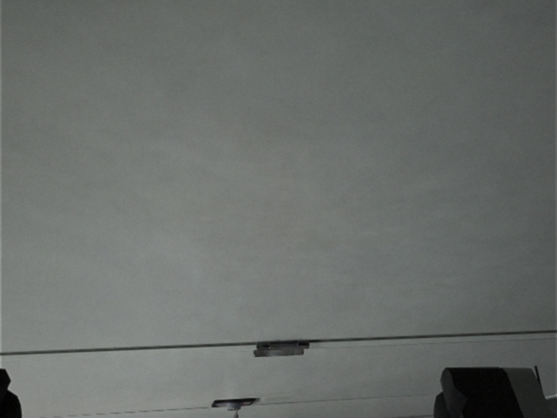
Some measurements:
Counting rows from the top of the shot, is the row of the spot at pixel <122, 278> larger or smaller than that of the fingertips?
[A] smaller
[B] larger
A
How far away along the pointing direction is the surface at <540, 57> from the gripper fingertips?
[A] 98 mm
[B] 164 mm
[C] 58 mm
B
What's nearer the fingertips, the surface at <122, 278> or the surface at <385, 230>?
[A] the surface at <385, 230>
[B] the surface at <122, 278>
A
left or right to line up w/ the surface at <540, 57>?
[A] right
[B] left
A
